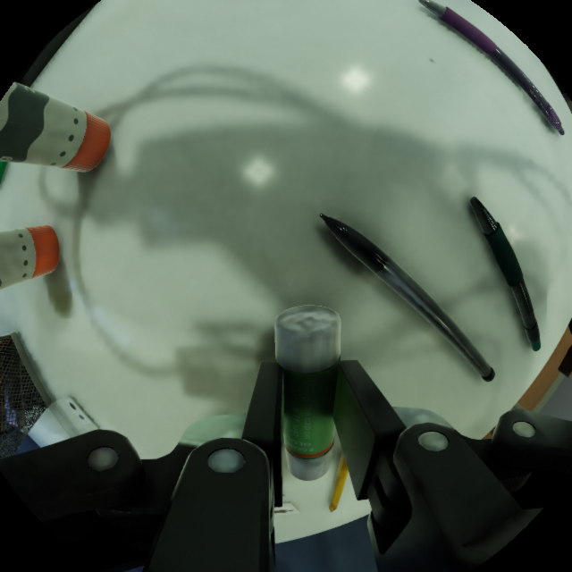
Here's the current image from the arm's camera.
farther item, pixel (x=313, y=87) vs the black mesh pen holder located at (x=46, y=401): The black mesh pen holder located at (x=46, y=401).
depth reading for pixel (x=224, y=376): 10 centimetres.
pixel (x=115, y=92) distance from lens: 6 centimetres.
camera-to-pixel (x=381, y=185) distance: 8 centimetres.
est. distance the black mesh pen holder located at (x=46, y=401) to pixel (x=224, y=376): 18 centimetres.
